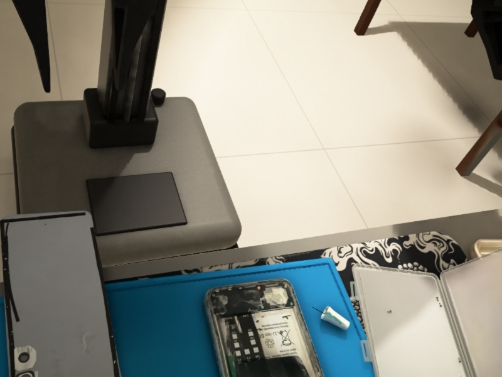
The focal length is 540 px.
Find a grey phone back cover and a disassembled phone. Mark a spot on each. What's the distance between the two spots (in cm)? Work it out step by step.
Grey phone back cover: at (44, 276), depth: about 41.4 cm
Disassembled phone: at (271, 375), depth: about 39.2 cm
Difference across the image: about 18.4 cm
Depth difference = 41.4 - 39.2 = 2.2 cm
Straight-line distance = sqrt(difference across the image^2 + depth difference^2) = sqrt(18.4^2 + 2.2^2) = 18.5 cm
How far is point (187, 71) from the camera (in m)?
1.899
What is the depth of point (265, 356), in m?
0.408
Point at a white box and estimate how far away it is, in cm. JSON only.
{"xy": [424, 337], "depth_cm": 46.0}
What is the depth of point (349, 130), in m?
1.889
